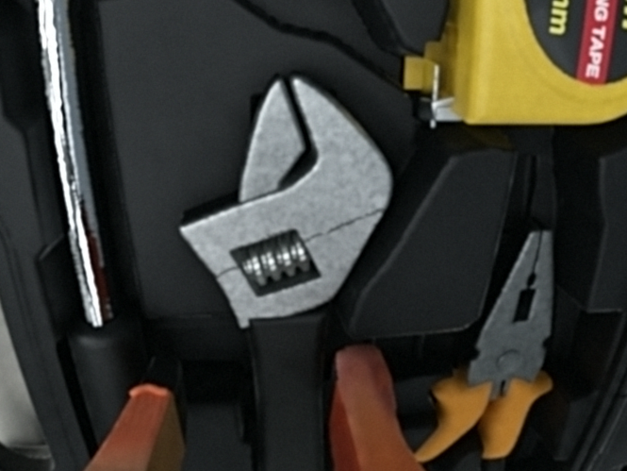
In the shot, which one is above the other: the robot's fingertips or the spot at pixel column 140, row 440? the robot's fingertips
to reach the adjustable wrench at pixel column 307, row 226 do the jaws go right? yes
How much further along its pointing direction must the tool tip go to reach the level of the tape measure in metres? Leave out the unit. 0.01
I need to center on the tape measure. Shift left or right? right
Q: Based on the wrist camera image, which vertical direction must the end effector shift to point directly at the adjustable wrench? up
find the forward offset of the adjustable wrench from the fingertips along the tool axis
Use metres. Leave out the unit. 0.01
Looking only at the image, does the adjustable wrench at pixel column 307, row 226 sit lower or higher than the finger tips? higher
